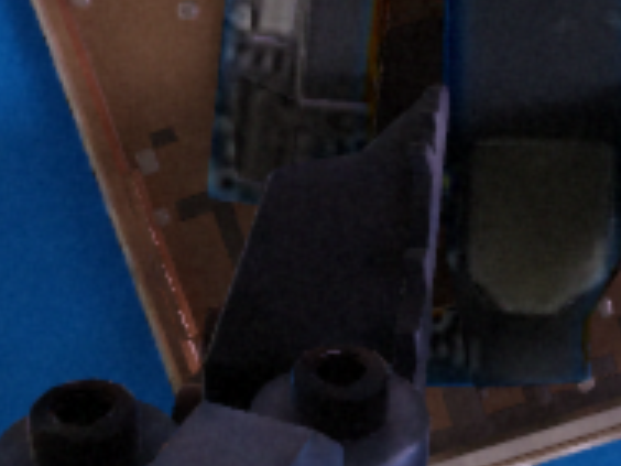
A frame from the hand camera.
camera range to the black speaker module at pixel [566, 123]:
12.7 cm
range to the spot at pixel [206, 233]:
14.9 cm
closer: the spot at pixel [348, 421] or the spot at pixel [431, 11]:
The spot at pixel [348, 421]
the black speaker module at pixel [566, 123] distance from the spot at pixel [431, 11]:
2.4 cm
the spot at pixel [424, 64] depth value:
14.3 cm
distance camera to the spot at pixel [295, 11]:
14.1 cm
camera depth of the spot at pixel [282, 90]:
14.2 cm
